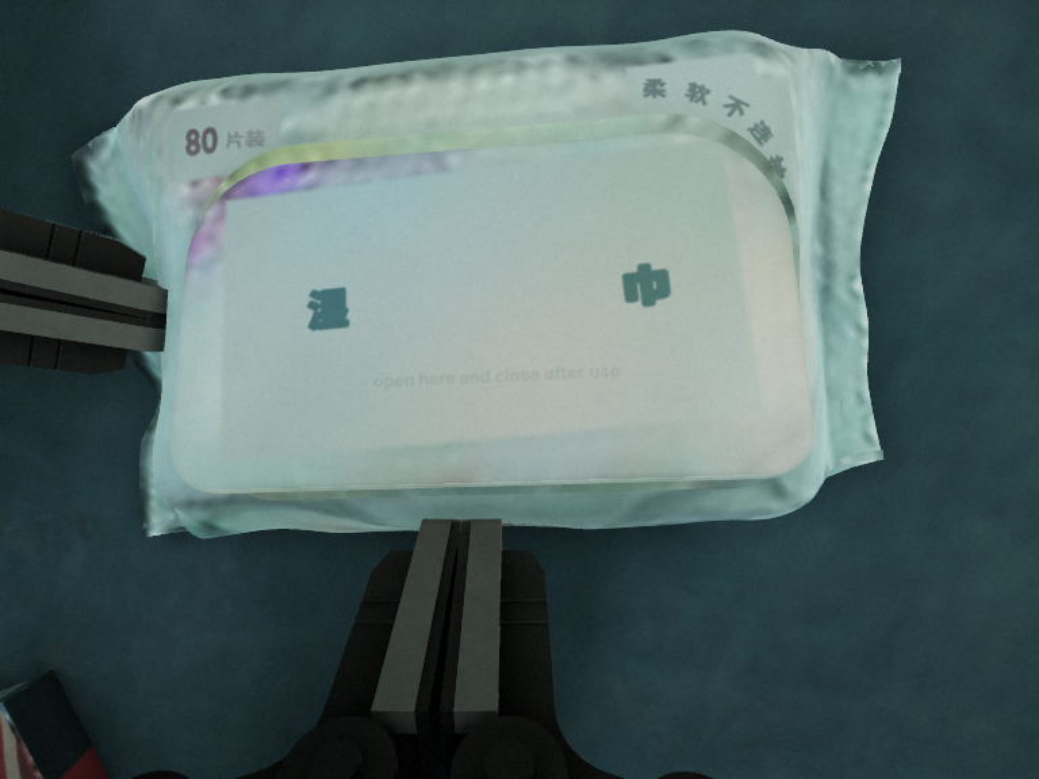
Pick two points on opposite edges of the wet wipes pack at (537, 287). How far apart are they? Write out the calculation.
True span ≈ 15.8 cm
Opposite edges: (166, 310), (860, 267)
Span in pixels = √((860 - 166)² + (310 - 267)²) = 695 px
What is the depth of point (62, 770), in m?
0.17
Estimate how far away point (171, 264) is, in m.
0.12
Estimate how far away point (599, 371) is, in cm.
9.5
